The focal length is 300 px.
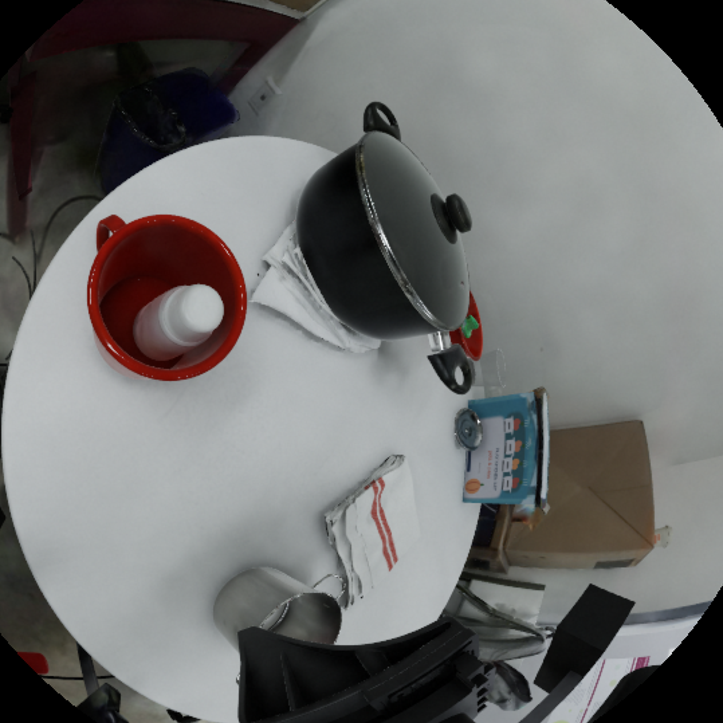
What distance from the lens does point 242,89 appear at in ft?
2.278

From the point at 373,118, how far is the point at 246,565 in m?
0.492

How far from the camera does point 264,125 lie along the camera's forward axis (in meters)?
0.779

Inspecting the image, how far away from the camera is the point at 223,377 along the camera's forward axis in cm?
23.1

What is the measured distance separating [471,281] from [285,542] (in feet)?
2.873

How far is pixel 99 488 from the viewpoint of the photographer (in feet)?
0.450

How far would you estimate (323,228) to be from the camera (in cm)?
25.4

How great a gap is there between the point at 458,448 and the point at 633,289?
73.1 centimetres

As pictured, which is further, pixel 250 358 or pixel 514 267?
pixel 514 267

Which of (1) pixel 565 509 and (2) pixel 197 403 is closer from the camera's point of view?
(2) pixel 197 403

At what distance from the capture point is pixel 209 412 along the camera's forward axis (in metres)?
0.217

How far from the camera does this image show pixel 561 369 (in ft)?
3.049

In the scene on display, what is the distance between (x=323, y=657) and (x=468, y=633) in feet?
0.230

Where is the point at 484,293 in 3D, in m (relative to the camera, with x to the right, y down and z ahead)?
(0.393, -0.215, 0.897)

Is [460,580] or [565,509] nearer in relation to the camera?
[565,509]

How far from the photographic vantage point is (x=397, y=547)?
0.358 metres

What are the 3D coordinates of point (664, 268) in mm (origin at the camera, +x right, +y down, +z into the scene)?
(891, -261, 544)
